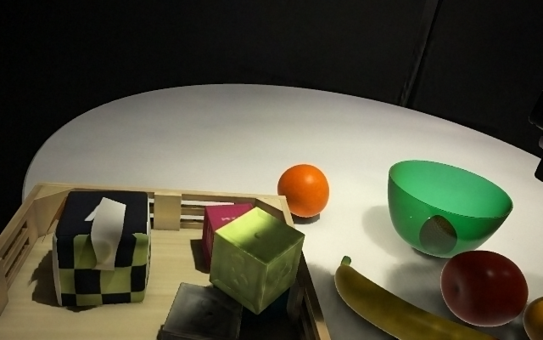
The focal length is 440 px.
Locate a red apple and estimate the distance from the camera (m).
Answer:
(497,302), 0.416 m

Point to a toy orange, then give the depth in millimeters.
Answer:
(302, 202), 564 millimeters

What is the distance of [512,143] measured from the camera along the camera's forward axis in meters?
1.63

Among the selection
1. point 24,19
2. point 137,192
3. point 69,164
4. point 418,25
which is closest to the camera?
point 137,192

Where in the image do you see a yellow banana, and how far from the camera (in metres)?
[421,322], 0.404 metres

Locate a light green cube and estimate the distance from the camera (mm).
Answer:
(259, 259), 326 mm

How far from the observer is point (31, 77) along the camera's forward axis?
1.25m

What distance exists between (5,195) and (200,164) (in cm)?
102.2

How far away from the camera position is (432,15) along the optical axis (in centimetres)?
138.4

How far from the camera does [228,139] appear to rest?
810 millimetres

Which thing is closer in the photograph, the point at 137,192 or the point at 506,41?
the point at 137,192

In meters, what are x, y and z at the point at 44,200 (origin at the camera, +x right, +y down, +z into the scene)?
(-0.239, 0.032, 0.463)

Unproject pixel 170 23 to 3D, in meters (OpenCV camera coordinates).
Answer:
(-0.288, -0.416, 1.248)

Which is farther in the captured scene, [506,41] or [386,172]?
[506,41]

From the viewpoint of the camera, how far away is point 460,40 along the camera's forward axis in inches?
54.73

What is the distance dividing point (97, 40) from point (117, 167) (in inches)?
28.85

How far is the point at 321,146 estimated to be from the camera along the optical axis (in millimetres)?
845

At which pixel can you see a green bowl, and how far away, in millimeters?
(423, 189), 635 millimeters

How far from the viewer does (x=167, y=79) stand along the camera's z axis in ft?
4.33

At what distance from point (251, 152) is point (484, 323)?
459 millimetres

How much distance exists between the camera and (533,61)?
1482mm

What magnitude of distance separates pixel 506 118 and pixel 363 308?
140.5 centimetres
